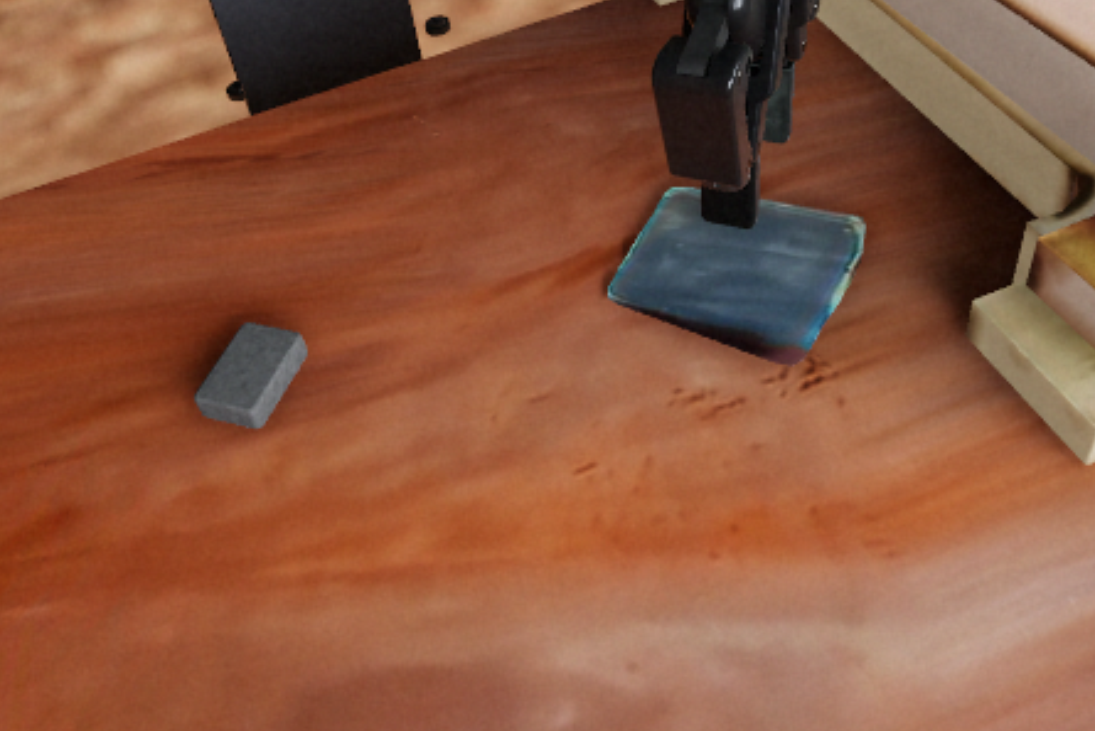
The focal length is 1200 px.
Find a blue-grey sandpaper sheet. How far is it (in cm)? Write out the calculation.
Location: (768, 301)
Opposite edges: (644, 225), (841, 298)
Span in the image = √((841 − 644)² + (298 − 225)²) = 210 px
Physical span ≈ 8.8 cm
Depth = focal length × physical span ÷ span in the image = 1200 × 8.8 ÷ 210 = 50.3 cm
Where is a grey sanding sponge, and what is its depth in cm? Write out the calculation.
Location: (264, 363)
Opposite edges: (222, 420), (280, 327)
Span in the image = √((280 − 222)² + (420 − 327)²) = 110 px
Physical span ≈ 4.3 cm
Depth = focal length × physical span ÷ span in the image = 1200 × 4.3 ÷ 110 = 46.9 cm
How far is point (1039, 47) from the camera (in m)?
0.450
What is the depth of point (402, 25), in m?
0.871
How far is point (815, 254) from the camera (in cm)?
47.1
